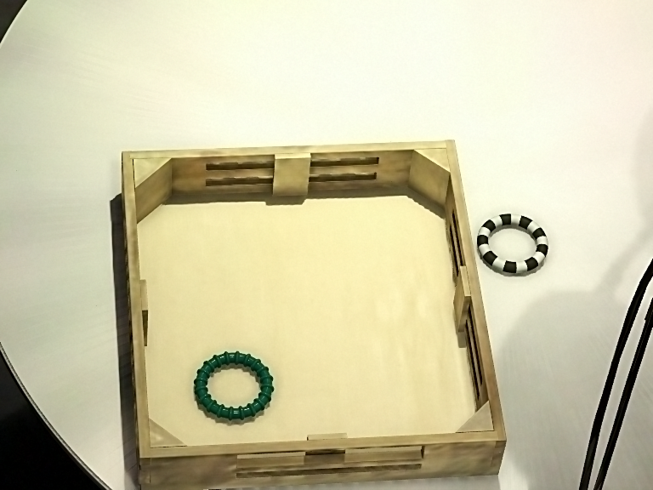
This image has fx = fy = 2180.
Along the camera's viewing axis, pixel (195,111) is 1.9 m out.
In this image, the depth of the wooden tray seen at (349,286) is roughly 1.8 m.
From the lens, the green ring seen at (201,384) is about 1.7 m away.
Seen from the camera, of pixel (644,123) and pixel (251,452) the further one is pixel (644,123).
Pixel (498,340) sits 1.8 m from the camera.
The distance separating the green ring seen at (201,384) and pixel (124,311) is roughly 0.1 m.
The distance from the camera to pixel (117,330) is 1.8 m.
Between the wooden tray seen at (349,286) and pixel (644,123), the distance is 0.3 m.
